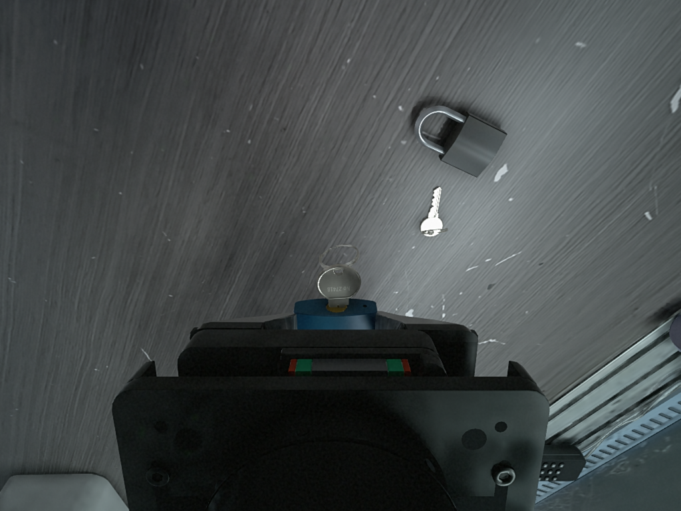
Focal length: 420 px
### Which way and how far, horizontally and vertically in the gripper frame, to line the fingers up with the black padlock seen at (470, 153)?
Right by 8.2 centimetres; up by 7.7 centimetres

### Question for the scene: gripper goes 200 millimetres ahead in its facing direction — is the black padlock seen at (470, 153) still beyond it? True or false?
False

